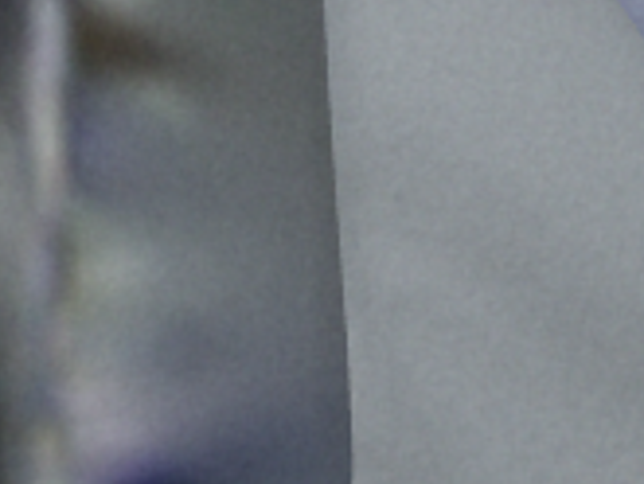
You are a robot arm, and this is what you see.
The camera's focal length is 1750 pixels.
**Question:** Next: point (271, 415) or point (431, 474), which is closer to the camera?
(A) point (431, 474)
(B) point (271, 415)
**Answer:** B

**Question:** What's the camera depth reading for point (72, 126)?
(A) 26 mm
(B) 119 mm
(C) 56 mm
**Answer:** B

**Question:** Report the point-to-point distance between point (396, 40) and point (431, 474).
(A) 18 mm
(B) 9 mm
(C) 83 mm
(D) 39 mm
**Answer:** C

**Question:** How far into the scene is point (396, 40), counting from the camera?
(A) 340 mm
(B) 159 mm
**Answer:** A

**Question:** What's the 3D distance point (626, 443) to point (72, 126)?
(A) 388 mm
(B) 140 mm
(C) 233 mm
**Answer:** C

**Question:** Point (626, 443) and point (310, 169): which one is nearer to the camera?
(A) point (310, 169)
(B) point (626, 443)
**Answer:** A

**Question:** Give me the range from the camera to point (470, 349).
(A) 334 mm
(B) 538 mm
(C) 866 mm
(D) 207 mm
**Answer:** A

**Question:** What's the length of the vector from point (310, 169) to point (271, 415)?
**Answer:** 19 mm

